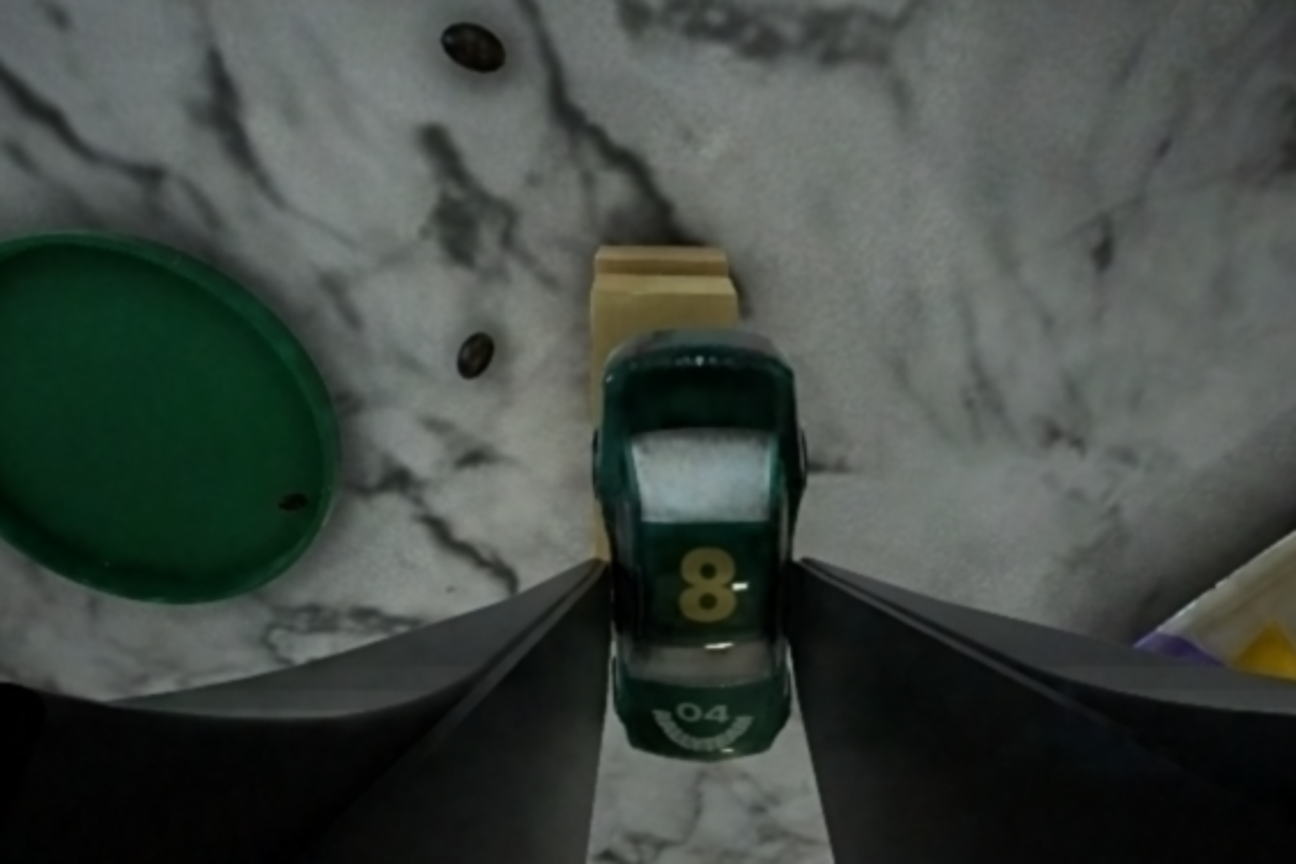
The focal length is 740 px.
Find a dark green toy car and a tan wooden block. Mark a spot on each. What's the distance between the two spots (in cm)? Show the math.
Dark green toy car: pixel (722, 460), depth ≈ 8.9 cm
Tan wooden block: pixel (605, 260), depth ≈ 13.8 cm
Difference across the image ≈ 4.0 cm
Depth difference = 13.8 - 8.9 = 4.9 cm
Total distance = √(difference across the image² + depth difference²) = √(4.0² + 4.9²) = 6.3 cm
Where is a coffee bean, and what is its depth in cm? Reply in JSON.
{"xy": [469, 44], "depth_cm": 13.1}
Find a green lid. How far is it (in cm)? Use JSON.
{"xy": [166, 444], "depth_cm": 16.5}
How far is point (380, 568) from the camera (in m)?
0.18
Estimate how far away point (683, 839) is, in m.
0.23
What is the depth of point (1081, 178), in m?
0.15
